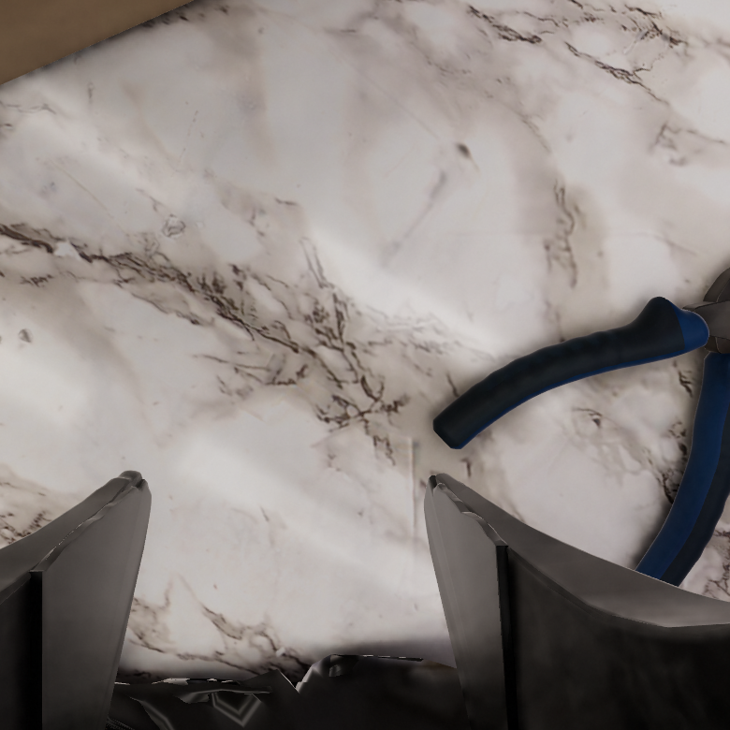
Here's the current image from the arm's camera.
| viewer distance to the blue handled pliers @ column 721, row 435 | 0.251m |
| nearest pick (the spot at column 638, row 605, the spot at column 134, row 284) | The spot at column 638, row 605 |
| Distance (the spot at column 267, row 724, the blue handled pliers @ column 721, row 435) | 0.212m |
| the spot at column 231, row 223 z distance from camera | 0.232m |
| camera-to-spot at column 124, row 396 distance | 0.236m |
| Euclidean the spot at column 231, row 223–the spot at column 124, row 396 | 0.082m |
| lens-to-spot at column 267, row 724 distance | 0.229m |
